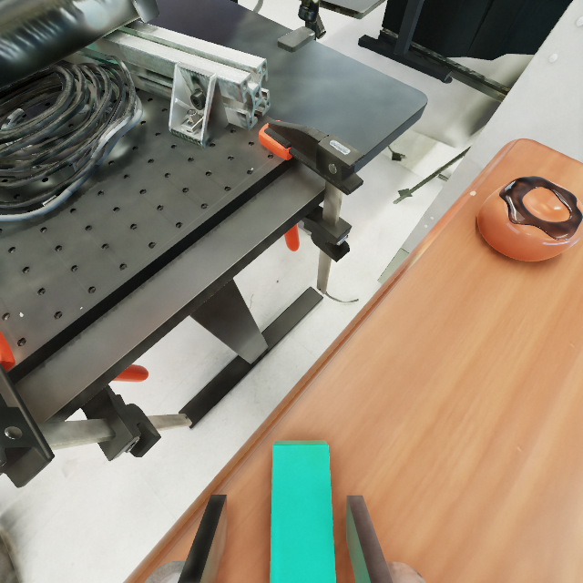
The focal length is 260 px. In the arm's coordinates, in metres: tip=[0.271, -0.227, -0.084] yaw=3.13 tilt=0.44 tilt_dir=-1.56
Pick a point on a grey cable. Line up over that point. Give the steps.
Grey cable: pixel (81, 181)
Where the gripper would land: (287, 497)
Offset right in the image ≈ -0.171 m
Offset up in the image ≈ 0.213 m
Image right, in the arm's axes = (cos(yaw), sin(yaw)) = (cos(3.13), sin(3.13)) = (-1.000, 0.012)
Image up, in the arm's axes = (-sin(yaw), cos(yaw)) = (-0.012, -1.000)
Move = offset right · image right + offset up · image up = -0.171 · (-1.000, 0.012) + 0.213 · (-0.012, -1.000) = (0.168, -0.215) m
New position = tip + move = (0.271, -0.227) + (0.168, -0.215) = (0.439, -0.442) m
Distance to move = √(0.168² + (-0.215)²) = 0.273 m
Lined up already (within 0.02 m)? 0.273 ≥ 0.02, so no
